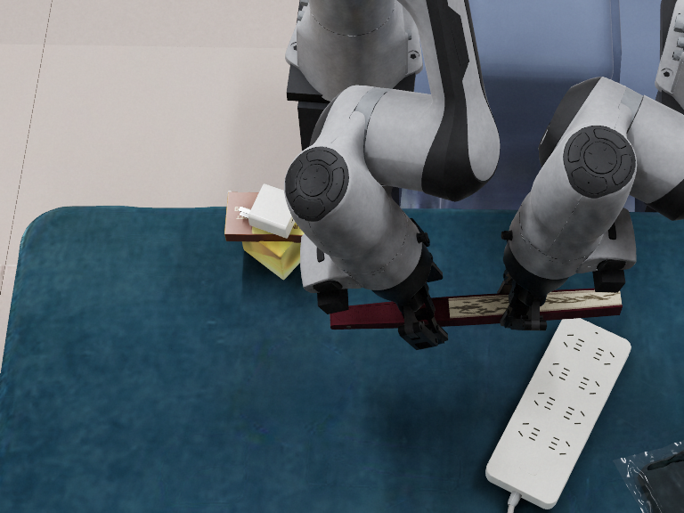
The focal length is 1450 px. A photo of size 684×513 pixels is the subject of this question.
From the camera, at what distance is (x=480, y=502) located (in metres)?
1.71

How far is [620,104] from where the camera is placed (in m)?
1.42

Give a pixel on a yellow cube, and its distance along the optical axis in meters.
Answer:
[274,258], 1.800 meters

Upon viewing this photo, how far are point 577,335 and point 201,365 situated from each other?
18.27 inches

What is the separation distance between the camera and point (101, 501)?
5.655 ft

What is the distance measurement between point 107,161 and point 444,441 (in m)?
1.19

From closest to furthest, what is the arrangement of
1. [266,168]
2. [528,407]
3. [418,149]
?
1. [418,149]
2. [528,407]
3. [266,168]

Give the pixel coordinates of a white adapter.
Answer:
(269, 217)

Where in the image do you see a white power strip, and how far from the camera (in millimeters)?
(571, 407), 1729 millimeters

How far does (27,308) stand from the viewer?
1839 millimetres

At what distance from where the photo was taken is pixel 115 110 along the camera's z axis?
275.8cm

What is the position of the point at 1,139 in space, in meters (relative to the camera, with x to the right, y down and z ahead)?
(-0.643, -0.221, 2.737)

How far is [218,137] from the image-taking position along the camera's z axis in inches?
107.29

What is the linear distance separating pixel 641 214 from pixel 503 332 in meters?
0.25

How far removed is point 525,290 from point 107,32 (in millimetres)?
1518

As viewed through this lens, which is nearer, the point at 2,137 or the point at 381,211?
the point at 381,211

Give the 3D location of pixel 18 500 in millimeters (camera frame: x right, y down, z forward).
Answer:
(-386, 290, 1727)

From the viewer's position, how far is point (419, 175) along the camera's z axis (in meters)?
1.40

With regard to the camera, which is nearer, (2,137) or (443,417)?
(443,417)

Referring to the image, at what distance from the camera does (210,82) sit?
278.0 centimetres
